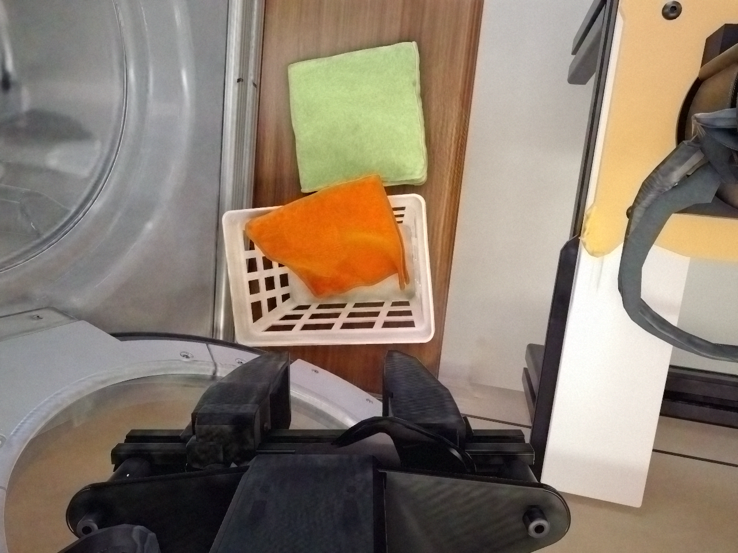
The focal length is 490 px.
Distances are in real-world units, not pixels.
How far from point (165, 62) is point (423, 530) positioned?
1.082ft

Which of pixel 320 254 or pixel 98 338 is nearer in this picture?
pixel 98 338

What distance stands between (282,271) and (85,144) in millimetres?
165

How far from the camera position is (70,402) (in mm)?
200

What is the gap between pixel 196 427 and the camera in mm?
113

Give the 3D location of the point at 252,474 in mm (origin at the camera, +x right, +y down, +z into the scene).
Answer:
(-23, 39, 95)

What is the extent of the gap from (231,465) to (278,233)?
0.795 feet

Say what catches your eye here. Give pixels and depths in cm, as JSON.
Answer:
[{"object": "orange towel", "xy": [328, 254], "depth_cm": 36.2}, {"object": "light green towel", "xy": [378, 97], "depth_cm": 37.1}, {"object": "washing machine", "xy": [102, 272], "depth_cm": 28.3}, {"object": "white basket", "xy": [420, 302], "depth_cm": 35.3}]

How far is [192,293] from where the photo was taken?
36.0cm

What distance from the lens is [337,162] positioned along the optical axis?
386 mm

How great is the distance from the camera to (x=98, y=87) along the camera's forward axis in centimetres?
32.1

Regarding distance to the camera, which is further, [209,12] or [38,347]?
[209,12]

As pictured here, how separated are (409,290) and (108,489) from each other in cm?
30.6

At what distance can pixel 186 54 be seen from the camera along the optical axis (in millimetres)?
322

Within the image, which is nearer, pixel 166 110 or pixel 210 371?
pixel 210 371

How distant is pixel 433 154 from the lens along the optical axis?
1.235 feet

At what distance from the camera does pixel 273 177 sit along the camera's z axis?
0.41 meters

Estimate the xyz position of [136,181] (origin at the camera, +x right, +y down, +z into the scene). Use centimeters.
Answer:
(-15.5, -6.4, 32.6)
